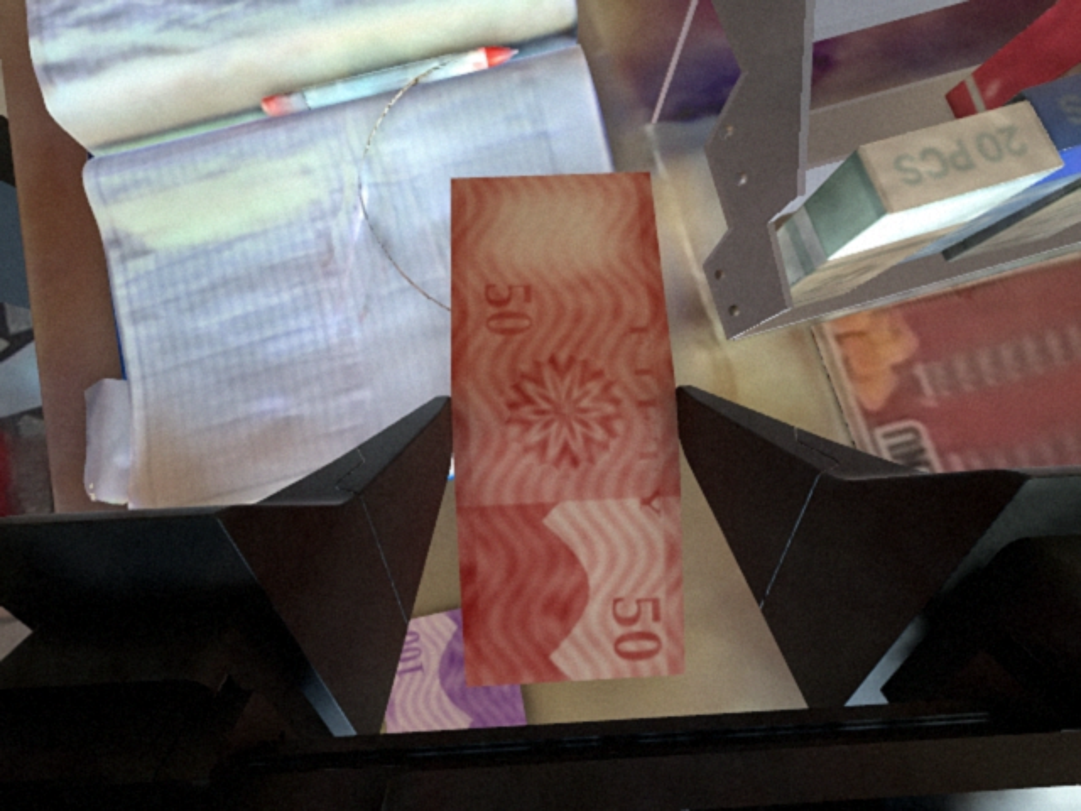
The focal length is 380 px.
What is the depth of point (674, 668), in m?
0.11
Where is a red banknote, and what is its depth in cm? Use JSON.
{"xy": [544, 443], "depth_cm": 10.9}
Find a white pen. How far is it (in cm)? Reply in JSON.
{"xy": [321, 98], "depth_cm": 19.6}
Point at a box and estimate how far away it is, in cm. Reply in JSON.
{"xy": [831, 228], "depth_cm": 13.0}
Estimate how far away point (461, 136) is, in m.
0.20
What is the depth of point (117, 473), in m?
0.19
